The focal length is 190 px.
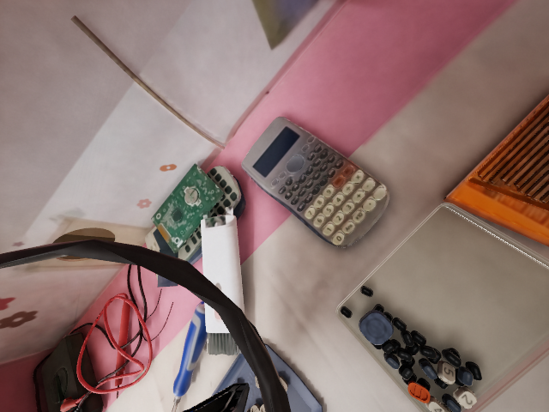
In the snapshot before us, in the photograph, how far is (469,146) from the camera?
15.2 centimetres

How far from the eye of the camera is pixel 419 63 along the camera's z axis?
0.185 meters

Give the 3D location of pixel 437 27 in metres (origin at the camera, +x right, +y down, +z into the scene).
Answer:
(0.162, -0.178, 0.187)

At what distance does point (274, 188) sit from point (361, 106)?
4.98 inches

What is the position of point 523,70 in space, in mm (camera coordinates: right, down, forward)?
(200, -109, 150)

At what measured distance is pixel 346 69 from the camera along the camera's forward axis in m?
0.217

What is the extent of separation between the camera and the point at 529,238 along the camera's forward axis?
12.5 centimetres

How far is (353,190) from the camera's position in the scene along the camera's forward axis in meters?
0.170

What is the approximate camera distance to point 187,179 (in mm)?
242

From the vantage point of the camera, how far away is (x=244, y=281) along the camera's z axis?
0.664 ft

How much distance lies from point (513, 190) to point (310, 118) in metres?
0.180

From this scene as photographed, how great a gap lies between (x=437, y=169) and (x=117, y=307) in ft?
1.389

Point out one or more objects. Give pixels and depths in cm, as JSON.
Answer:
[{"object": "green circuit board", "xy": [176, 211], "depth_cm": 23.6}, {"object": "clear plastic tray", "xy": [446, 274], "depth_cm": 13.7}, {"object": "grey calculator", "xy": [311, 190], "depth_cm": 18.5}, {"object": "white button", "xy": [449, 370], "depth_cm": 12.0}]

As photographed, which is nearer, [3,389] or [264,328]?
[264,328]

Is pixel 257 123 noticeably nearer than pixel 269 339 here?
No

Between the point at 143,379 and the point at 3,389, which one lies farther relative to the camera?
the point at 3,389

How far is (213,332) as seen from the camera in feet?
0.583

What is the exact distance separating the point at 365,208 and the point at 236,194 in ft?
0.447
